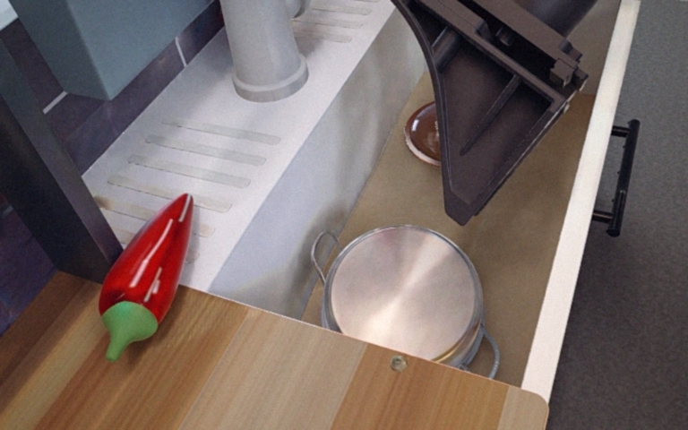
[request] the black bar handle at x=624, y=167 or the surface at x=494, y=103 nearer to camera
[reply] surface at x=494, y=103
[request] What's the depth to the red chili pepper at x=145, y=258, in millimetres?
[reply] 280
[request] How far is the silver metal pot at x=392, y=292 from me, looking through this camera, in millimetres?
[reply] 351
